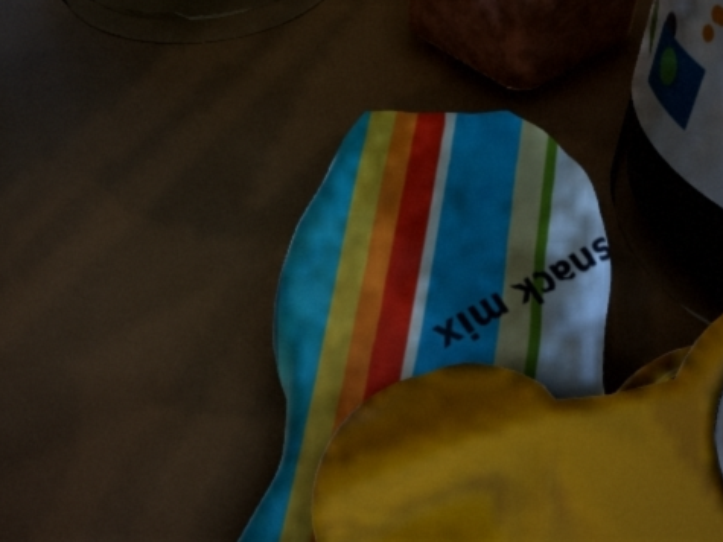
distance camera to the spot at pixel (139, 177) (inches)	6.2
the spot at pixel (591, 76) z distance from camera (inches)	7.0
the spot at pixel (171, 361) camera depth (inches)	4.9
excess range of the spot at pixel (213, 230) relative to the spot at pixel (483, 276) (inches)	2.1
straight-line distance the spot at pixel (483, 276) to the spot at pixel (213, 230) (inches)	2.7
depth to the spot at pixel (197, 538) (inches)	4.1
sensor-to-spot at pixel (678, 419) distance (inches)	3.0
